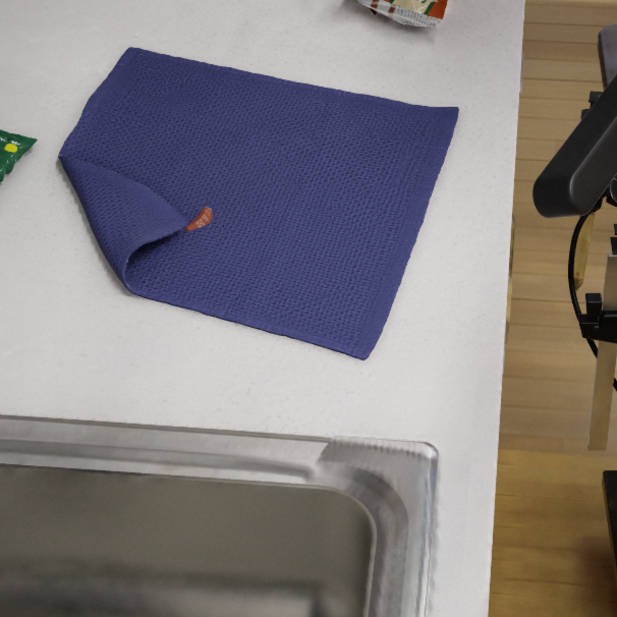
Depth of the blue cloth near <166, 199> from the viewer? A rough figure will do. 1.7 m
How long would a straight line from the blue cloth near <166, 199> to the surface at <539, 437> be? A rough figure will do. 1.1 m
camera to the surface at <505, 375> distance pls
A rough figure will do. 2.8 m
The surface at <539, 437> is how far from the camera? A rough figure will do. 2.7 m
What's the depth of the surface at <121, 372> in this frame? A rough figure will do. 1.6 m
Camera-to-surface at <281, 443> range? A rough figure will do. 1.5 m
